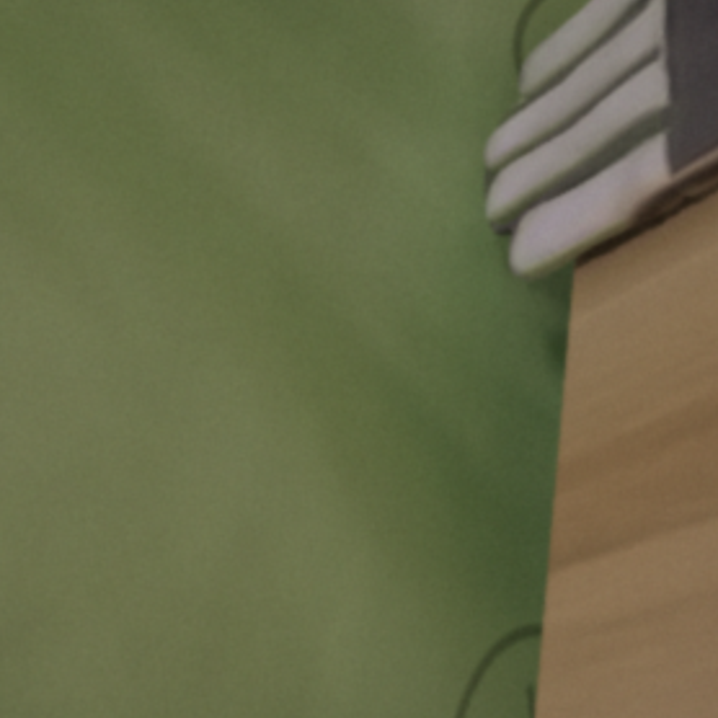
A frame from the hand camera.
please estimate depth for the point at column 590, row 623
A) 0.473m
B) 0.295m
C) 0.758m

B)

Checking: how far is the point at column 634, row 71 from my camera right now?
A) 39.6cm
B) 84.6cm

A)

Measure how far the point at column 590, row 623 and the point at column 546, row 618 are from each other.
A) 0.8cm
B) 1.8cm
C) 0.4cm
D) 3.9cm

B)

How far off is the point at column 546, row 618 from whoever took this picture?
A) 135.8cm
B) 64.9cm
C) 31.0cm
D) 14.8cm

C)

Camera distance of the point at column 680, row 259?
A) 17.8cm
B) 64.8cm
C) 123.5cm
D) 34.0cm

D)

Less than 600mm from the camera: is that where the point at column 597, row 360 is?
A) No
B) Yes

B)

